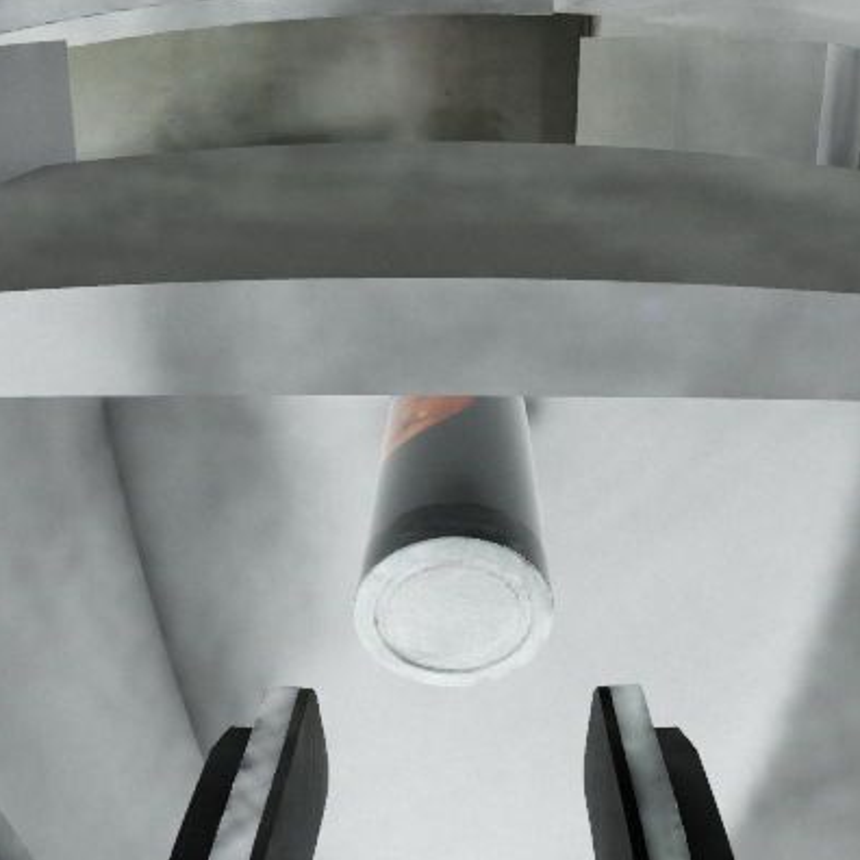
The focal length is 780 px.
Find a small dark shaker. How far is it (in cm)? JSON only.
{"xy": [500, 465], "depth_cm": 17.2}
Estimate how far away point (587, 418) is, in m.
0.235
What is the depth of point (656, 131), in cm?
45.1
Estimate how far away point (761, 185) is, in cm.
16.6
